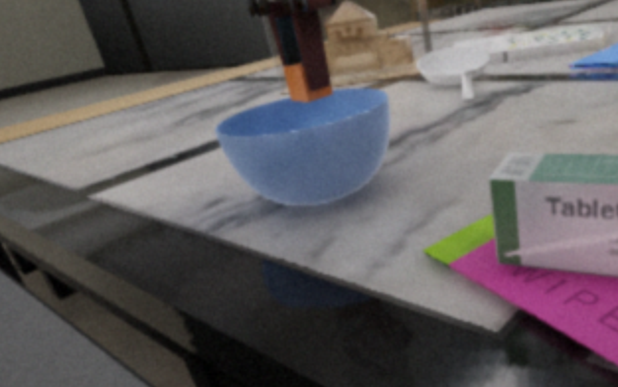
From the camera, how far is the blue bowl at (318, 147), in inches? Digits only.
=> 15.9
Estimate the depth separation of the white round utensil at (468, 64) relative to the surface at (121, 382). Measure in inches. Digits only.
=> 24.0
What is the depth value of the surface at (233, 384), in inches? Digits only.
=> 16.0
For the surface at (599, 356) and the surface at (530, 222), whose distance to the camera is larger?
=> surface at (530, 222)
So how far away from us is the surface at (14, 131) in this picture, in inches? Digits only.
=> 62.1
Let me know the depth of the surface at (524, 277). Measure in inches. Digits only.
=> 10.6
